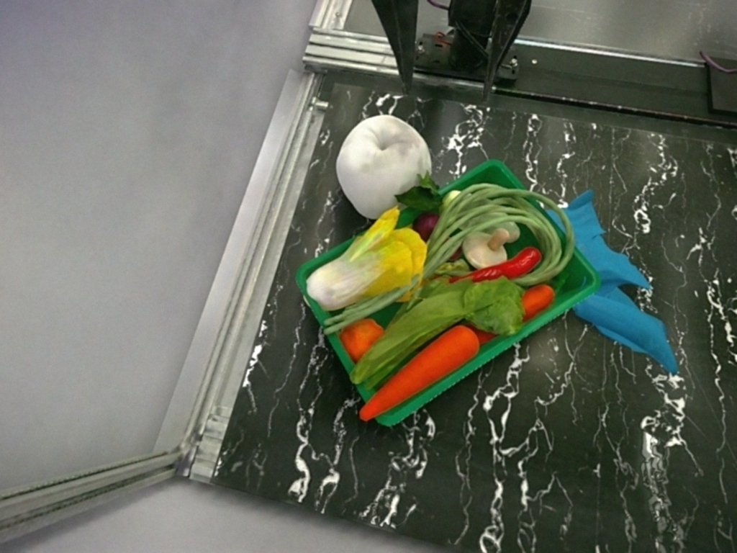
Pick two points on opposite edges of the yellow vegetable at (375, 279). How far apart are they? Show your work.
Actual size ≈ 14.3 cm
Edge pixels: (344, 306), (422, 240)
Size in pixels = √((422 − 344)² + (306 − 240)²) = 102 px
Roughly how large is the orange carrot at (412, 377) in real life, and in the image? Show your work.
Actual size ≈ 17.7 cm
Edge pixels: (359, 415), (474, 333)
Size in pixels = √((474 − 359)² + (415 − 333)²) = 141 px
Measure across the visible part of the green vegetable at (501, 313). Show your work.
Actual size ≈ 4.8 cm
Edge pixels: (493, 302), (516, 333)
Size in pixels = √((516 − 493)² + (333 − 302)²) = 39 px
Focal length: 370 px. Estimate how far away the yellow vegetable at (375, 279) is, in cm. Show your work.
Depth = focal length × actual size / size in pixels = 370 × 14.3 / 102 = 51.9 cm
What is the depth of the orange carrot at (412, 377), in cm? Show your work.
Depth = focal length × actual size / size in pixels = 370 × 17.7 / 141 = 46.4 cm
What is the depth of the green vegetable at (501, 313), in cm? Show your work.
Depth = focal length × actual size / size in pixels = 370 × 4.8 / 39 = 45.5 cm
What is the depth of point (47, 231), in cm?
31.3
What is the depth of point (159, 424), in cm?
53.2
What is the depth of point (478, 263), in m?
0.521
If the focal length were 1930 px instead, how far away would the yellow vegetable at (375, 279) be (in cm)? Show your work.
Depth = focal length × actual size / size in pixels = 1930 × 14.3 / 102 = 270.6 cm
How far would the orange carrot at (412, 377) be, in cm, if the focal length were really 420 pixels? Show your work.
Depth = focal length × actual size / size in pixels = 420 × 17.7 / 141 = 52.7 cm
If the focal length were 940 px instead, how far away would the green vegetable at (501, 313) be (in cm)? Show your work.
Depth = focal length × actual size / size in pixels = 940 × 4.8 / 39 = 115.7 cm
